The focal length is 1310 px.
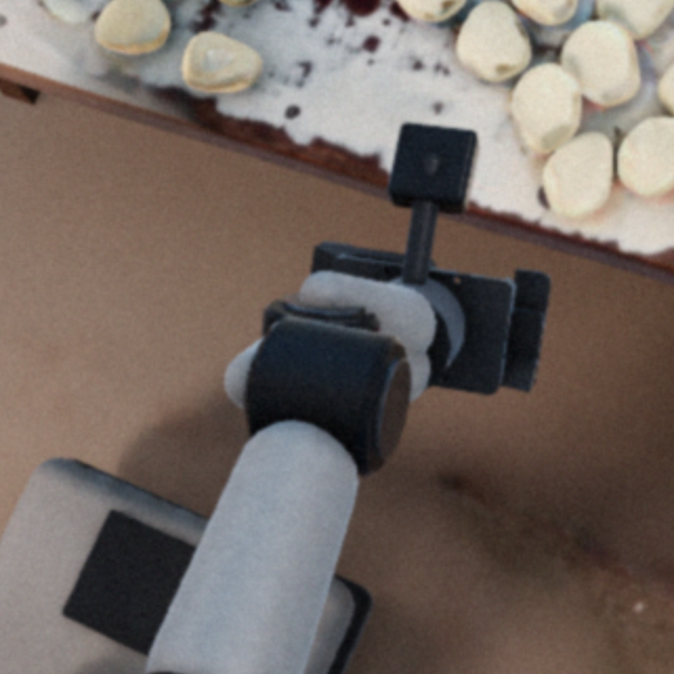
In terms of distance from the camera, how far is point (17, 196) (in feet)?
6.801

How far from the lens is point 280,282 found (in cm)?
195.5

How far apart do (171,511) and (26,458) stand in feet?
1.188

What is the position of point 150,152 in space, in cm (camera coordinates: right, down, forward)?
(-29.3, -28.8, 205.6)

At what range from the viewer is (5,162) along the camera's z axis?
209.5cm

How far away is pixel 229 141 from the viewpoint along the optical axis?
1.013m

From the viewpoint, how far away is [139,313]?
197.8cm

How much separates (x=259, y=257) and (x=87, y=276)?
0.272 m

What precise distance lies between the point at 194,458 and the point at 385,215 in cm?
45.8

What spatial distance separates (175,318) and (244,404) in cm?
140.3

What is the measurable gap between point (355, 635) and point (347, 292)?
1124 mm

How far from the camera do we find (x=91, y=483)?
1.702 metres

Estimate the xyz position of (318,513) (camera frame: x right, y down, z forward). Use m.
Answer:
(-0.008, 0.073, 0.535)

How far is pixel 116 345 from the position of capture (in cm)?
196.9

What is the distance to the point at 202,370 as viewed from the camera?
1.934m

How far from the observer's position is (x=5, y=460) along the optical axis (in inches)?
76.56

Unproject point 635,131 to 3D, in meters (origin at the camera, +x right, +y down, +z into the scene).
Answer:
(0.206, -0.142, 0.926)
